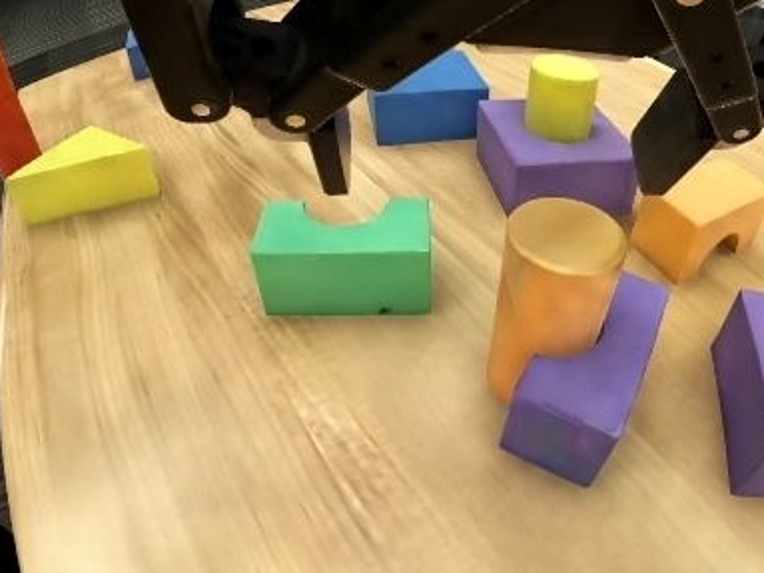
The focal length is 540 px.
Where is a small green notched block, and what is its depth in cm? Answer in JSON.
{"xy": [362, 284], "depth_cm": 22.9}
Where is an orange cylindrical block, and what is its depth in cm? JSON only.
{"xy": [575, 272], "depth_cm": 15.0}
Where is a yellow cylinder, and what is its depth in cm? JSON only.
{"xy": [561, 102], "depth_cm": 26.0}
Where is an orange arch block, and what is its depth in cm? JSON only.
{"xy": [693, 206], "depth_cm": 23.3}
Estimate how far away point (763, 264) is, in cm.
25.9
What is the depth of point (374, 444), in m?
0.196
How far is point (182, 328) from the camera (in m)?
0.240
